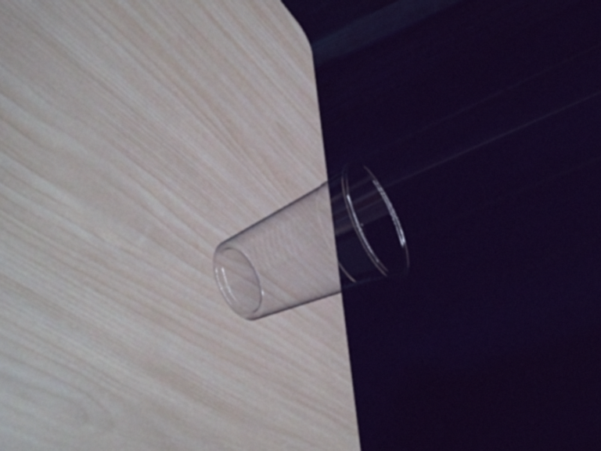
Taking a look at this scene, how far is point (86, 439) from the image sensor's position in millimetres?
267

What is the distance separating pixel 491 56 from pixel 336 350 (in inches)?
63.28

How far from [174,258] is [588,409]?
43.20 inches

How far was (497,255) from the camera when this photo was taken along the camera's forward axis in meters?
1.547

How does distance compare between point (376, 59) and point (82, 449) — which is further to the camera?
point (376, 59)

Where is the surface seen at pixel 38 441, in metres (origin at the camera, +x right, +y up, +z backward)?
(-0.092, -0.076, -0.249)

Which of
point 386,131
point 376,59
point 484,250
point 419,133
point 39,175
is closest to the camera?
point 39,175

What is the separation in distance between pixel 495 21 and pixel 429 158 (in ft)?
1.261

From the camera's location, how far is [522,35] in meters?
1.870

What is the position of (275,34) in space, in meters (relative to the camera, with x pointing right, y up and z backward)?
(-0.023, 0.174, -0.634)

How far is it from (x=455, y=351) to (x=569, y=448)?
0.321 meters

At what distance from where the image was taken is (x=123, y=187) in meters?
0.349

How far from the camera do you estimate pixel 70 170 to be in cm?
32.1

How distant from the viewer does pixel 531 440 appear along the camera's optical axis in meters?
1.268

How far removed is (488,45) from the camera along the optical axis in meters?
1.629

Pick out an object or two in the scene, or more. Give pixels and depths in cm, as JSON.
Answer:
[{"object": "clear plastic cup", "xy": [279, 274], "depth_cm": 36.7}]

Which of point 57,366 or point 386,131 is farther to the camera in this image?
point 386,131

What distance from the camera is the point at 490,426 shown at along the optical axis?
52.27 inches
